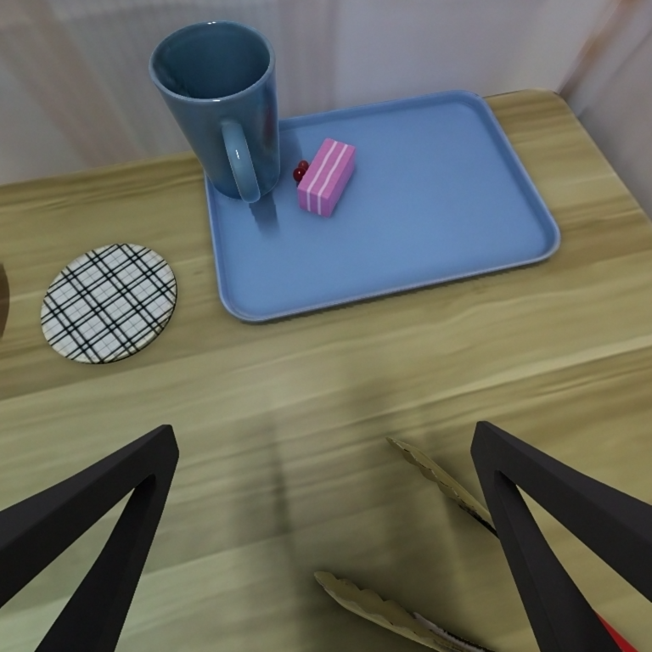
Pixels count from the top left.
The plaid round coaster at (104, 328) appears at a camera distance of 26 centimetres.
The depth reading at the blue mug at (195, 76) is 26 centimetres.
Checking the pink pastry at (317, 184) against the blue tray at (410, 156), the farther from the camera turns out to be the blue tray.
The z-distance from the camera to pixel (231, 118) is 22 centimetres.
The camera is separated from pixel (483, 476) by 10 centimetres.
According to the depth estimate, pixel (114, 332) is 26 centimetres from the camera.
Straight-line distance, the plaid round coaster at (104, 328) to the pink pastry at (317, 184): 21 centimetres.
